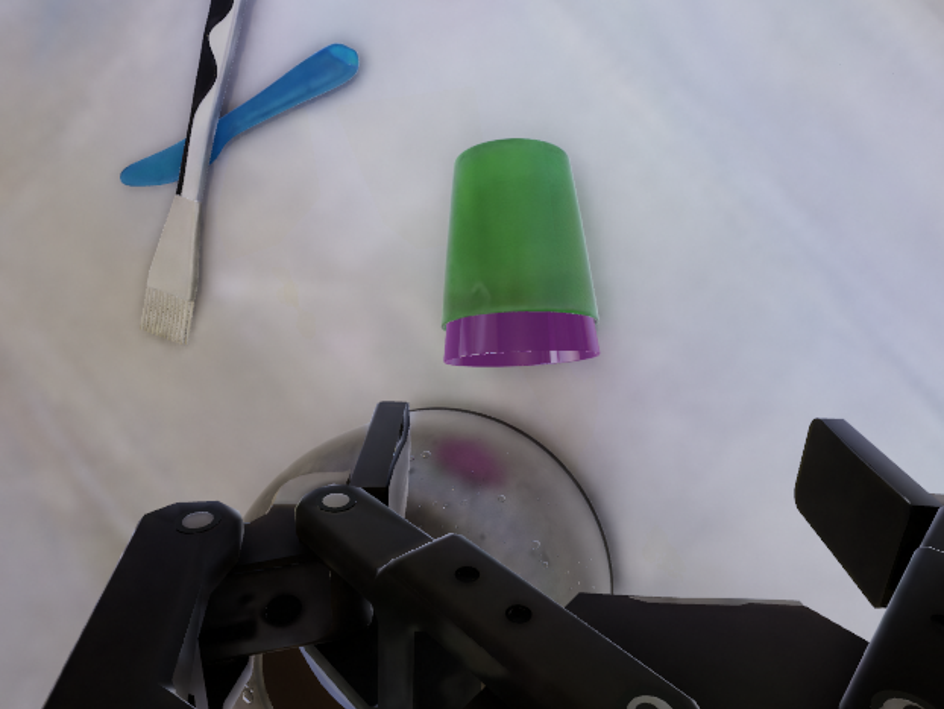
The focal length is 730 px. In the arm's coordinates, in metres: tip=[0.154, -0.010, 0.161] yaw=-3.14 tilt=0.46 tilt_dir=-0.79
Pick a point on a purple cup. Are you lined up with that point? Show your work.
Purple cup: at (492, 348)
Going straight down, the gripper lands at: (663, 379)
Offset right in the image ≈ -0.070 m
Offset up in the image ≈ 0.014 m
Image right, in the arm's axes = (cos(yaw), sin(yaw)) = (cos(-3.14), sin(-3.14)) = (-1.000, -0.002)
Image up, in the arm's axes = (-sin(yaw), cos(yaw)) = (0.002, -1.000)
Move = offset right × image right + offset up × image up = -0.070 × (-1.000, -0.002) + 0.014 × (0.002, -1.000) = (0.070, -0.014) m
Target = tip + move = (0.154, -0.010) + (0.070, -0.014) = (0.224, -0.024) m
Length of the move = √(0.070² + (-0.014)²) = 0.071 m
Lined up (within 0.02 m)? 0.071 ≥ 0.02, so no
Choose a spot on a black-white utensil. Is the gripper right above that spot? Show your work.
Black-white utensil: at (166, 286)
Going straight down, the gripper lands at: (663, 379)
Offset right in the image ≈ -0.296 m
Offset up in the image ≈ 0.039 m
Image right, in the arm's axes = (cos(yaw), sin(yaw)) = (cos(-3.14), sin(-3.14)) = (-1.000, -0.002)
Image up, in the arm's axes = (-sin(yaw), cos(yaw)) = (0.002, -1.000)
Move = offset right × image right + offset up × image up = -0.296 × (-1.000, -0.002) + 0.039 × (0.002, -1.000) = (0.296, -0.038) m
Target = tip + move = (0.154, -0.010) + (0.296, -0.038) = (0.450, -0.048) m
Length of the move = √(0.296² + (-0.038)²) = 0.298 m
Lined up (within 0.02 m)? 0.298 ≥ 0.02, so no
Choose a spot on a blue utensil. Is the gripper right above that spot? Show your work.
Blue utensil: at (345, 59)
Going straight down, the gripper lands at: (663, 379)
Offset right in the image ≈ -0.182 m
Offset up in the image ≈ 0.167 m
Image right, in the arm's axes = (cos(yaw), sin(yaw)) = (cos(-3.14), sin(-3.14)) = (-1.000, -0.002)
Image up, in the arm's axes = (-sin(yaw), cos(yaw)) = (0.002, -1.000)
Move = offset right × image right + offset up × image up = -0.182 × (-1.000, -0.002) + 0.167 × (0.002, -1.000) = (0.182, -0.167) m
Target = tip + move = (0.154, -0.010) + (0.182, -0.167) = (0.336, -0.177) m
Length of the move = √(0.182² + (-0.167)²) = 0.247 m
Lined up (within 0.02 m)? 0.247 ≥ 0.02, so no
